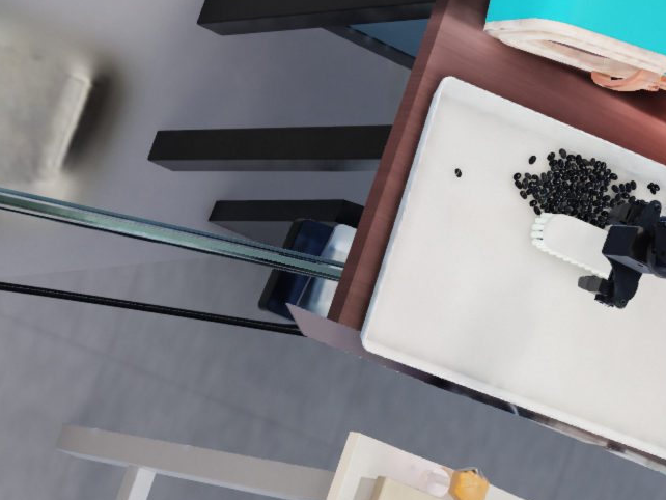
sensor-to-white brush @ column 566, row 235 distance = 2.9 meters
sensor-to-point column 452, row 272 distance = 2.8 meters
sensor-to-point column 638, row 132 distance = 2.9 meters
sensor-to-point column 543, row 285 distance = 2.9 meters
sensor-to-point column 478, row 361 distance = 2.8 meters
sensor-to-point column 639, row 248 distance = 2.7 meters
